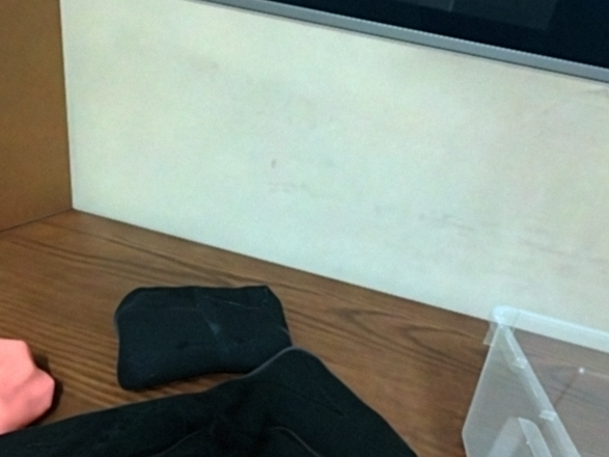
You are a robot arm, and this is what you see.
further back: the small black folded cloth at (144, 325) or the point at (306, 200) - The point at (306, 200).
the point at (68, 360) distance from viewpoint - 36 cm.
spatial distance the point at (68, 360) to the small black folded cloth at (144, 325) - 8 cm.
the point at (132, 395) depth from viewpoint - 33 cm.
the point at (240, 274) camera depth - 57 cm.
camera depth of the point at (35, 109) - 58 cm.
